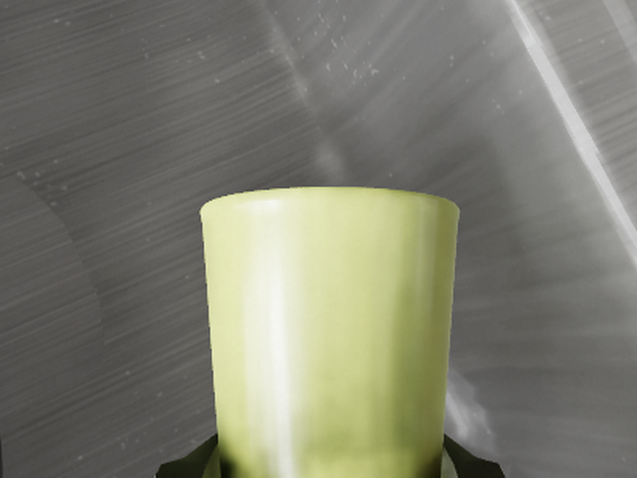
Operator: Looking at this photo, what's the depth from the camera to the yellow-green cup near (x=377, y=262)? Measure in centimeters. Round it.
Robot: 17 cm.
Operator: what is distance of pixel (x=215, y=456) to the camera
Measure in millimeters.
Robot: 188 mm.
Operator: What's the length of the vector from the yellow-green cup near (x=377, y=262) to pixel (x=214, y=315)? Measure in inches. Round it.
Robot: 2 in.
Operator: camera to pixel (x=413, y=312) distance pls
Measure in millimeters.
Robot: 172 mm.
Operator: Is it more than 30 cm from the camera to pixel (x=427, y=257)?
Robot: No.
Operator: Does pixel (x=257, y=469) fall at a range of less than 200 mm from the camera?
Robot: Yes.
